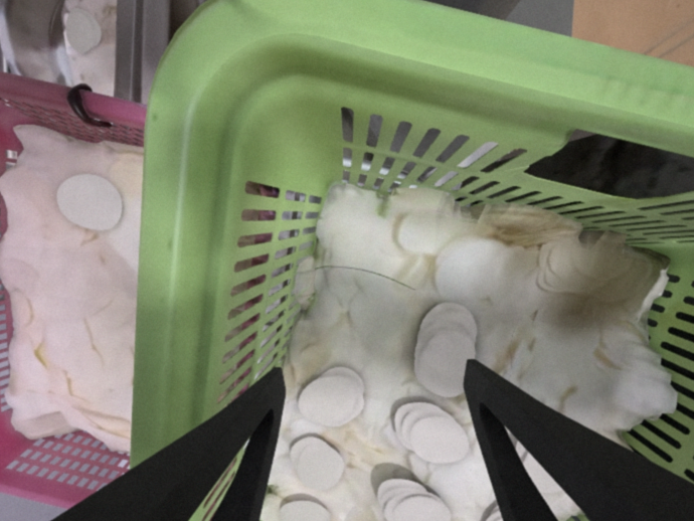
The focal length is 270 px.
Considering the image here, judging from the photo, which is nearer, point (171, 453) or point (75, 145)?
point (171, 453)

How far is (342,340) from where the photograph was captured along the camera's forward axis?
0.288m

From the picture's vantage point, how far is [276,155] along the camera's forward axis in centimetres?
16.4

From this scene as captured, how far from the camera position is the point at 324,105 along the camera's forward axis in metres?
0.138

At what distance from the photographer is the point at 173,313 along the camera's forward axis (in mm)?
126

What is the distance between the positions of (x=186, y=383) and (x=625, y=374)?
36.8 cm

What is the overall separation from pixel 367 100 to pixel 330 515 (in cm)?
43.7

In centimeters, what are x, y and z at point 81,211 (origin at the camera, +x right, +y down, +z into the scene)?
(-26.4, -4.8, 27.8)

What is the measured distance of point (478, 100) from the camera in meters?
0.116

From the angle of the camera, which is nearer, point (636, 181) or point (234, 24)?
point (234, 24)

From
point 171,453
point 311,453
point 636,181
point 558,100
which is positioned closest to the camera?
point 171,453

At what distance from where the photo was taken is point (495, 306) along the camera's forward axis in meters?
0.255

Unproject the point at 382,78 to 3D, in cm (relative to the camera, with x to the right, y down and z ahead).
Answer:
(1.5, -7.6, 11.8)

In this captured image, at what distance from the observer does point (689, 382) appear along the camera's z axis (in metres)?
0.221

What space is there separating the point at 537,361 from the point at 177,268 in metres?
0.316

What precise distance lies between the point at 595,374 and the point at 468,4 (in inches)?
19.78

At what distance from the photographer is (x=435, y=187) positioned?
0.228 metres
